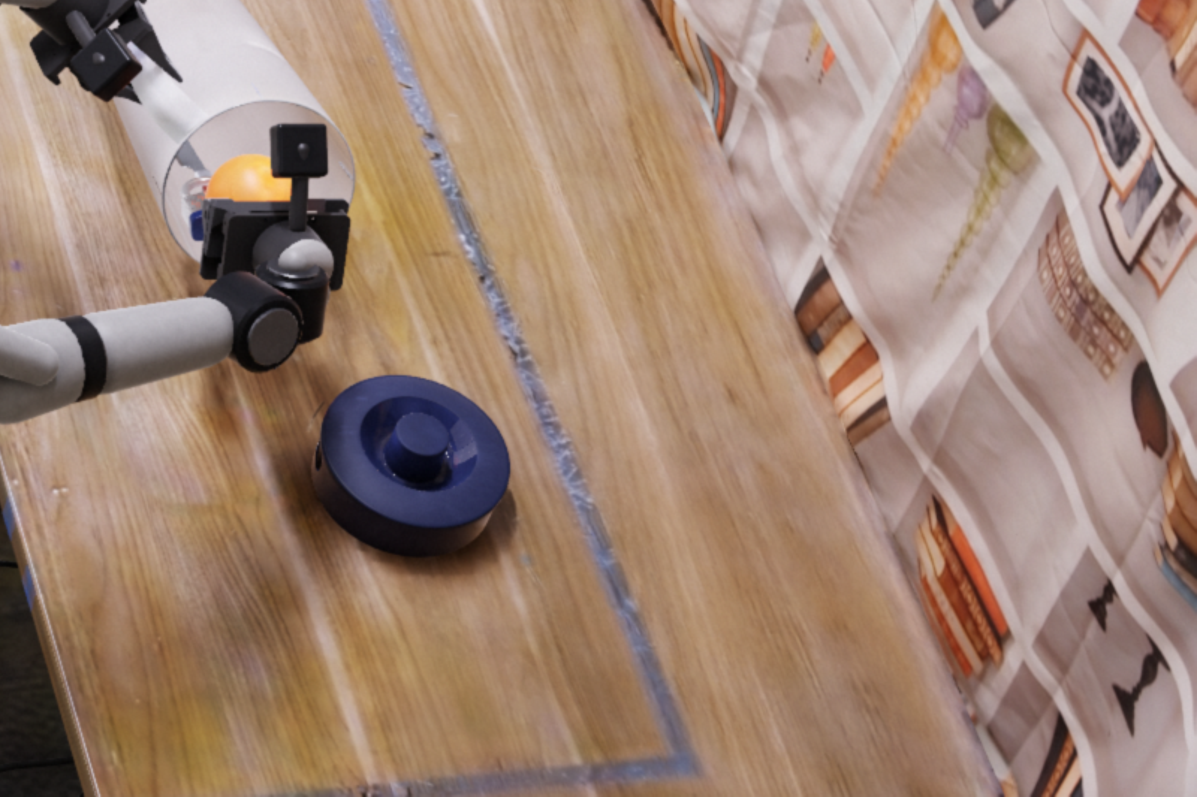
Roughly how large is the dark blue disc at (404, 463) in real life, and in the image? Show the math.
True span ≈ 15.4 cm
Opposite edges: (321, 422), (493, 508)
Span in pixels = √((493 - 321)² + (508 - 422)²) = 192 px
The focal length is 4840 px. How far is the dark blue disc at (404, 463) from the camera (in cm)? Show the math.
Depth = focal length · true span / span in pixels = 4840 · 15.4 / 192 = 388.2 cm
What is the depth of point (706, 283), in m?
4.18
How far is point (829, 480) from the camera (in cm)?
405.9
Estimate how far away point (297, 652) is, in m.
3.79
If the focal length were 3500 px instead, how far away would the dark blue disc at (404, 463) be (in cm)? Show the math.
Depth = focal length · true span / span in pixels = 3500 · 15.4 / 192 = 280.7 cm
